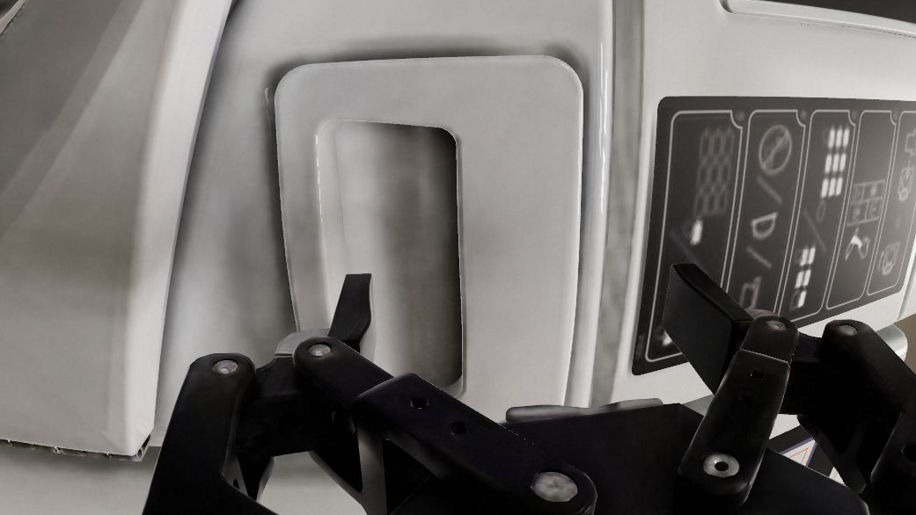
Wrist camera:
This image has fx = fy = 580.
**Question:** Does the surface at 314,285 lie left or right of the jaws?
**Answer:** left

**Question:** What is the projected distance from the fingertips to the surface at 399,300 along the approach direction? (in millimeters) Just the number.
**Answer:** 19

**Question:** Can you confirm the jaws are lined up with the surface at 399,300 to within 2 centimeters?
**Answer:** No

